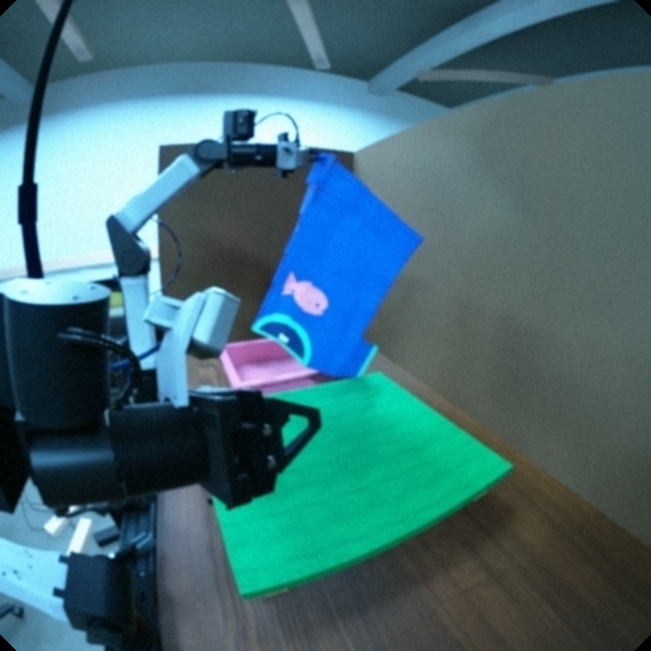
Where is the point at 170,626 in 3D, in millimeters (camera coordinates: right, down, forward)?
(-198, 384, 223)

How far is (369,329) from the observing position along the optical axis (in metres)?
1.206

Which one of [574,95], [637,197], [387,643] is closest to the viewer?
[387,643]

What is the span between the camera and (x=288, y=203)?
113.0 centimetres

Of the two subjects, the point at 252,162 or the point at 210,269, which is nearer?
the point at 252,162

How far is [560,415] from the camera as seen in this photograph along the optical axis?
0.471 m

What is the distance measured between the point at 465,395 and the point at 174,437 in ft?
2.463

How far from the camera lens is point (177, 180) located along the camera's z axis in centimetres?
50.1

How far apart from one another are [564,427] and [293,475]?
52.5 cm

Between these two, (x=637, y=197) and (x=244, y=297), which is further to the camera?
(x=244, y=297)

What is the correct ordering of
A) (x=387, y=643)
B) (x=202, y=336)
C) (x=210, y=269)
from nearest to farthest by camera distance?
(x=202, y=336) → (x=387, y=643) → (x=210, y=269)

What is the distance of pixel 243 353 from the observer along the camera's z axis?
0.992 metres

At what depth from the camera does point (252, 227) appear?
3.635 ft

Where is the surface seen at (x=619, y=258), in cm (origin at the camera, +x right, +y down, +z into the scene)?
(48.9, -11.1, 33.9)

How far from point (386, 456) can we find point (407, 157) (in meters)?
0.845

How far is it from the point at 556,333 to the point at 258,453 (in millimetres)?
582

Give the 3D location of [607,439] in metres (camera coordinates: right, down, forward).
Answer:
(0.510, 0.207, 0.365)

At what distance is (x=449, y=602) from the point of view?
275 mm

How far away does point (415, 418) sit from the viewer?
1.989 ft

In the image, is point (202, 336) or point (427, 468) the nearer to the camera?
point (202, 336)

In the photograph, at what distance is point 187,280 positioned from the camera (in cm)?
107.4

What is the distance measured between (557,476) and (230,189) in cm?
130.3

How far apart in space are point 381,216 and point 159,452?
2.005 ft
